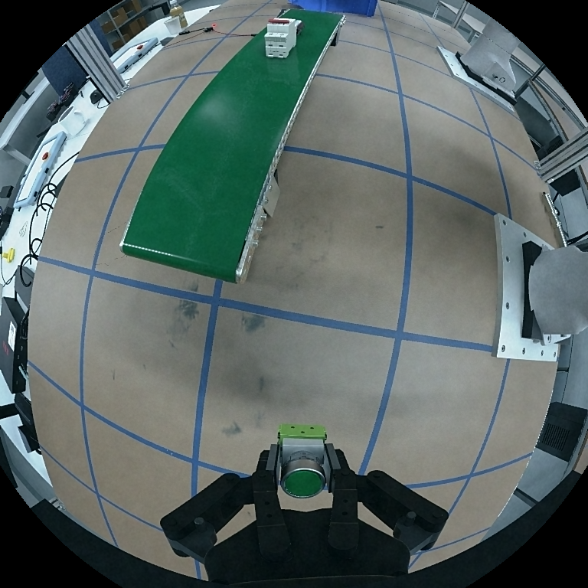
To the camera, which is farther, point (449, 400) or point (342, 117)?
point (342, 117)

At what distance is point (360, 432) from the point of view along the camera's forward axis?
0.871 feet

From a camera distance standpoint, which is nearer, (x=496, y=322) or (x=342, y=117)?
(x=496, y=322)

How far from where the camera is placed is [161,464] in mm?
256

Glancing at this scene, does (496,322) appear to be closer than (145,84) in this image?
Yes

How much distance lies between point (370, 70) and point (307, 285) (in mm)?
525

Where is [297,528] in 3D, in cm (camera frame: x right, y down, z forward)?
(0.2, 10.4, 6.7)

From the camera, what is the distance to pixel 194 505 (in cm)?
7.4

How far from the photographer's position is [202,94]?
0.789ft

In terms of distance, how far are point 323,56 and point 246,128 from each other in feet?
0.906

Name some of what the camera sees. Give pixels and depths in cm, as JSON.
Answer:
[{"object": "green conveyor belt", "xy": [229, 150], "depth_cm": 23.2}, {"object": "push button switch", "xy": [309, 441], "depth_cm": 14.9}, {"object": "white circuit breaker", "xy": [278, 40], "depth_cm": 21.7}]

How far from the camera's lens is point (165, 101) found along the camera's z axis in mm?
326

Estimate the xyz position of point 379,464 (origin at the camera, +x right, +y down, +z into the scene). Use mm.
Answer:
(123, 245, 259)

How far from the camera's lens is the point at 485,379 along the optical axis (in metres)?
0.271

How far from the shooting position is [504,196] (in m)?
0.306

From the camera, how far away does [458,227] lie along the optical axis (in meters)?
0.296

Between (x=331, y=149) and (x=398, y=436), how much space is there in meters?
0.430

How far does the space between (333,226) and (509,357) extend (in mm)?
360
